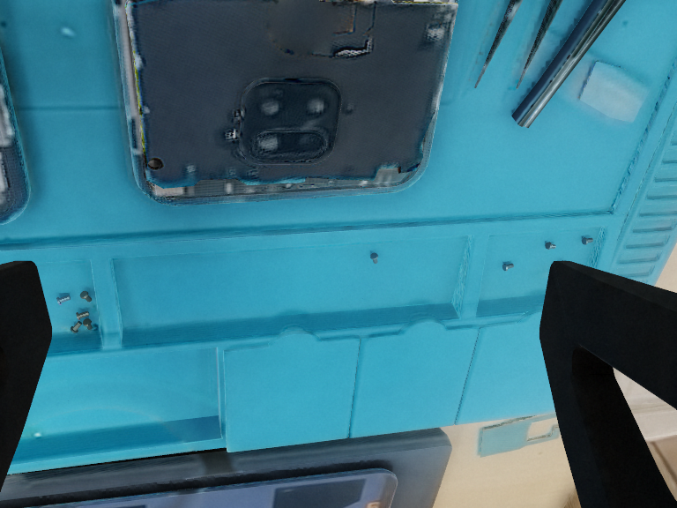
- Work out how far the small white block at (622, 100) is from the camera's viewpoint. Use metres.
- 0.186 metres
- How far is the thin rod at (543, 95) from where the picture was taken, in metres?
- 0.174 metres
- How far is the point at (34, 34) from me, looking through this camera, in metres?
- 0.145 metres
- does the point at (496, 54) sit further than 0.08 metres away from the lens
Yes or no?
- yes
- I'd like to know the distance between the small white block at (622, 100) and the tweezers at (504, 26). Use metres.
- 0.047 metres
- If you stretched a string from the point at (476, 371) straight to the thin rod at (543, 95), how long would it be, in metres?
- 0.102 metres
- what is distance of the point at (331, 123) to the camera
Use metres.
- 0.159 metres
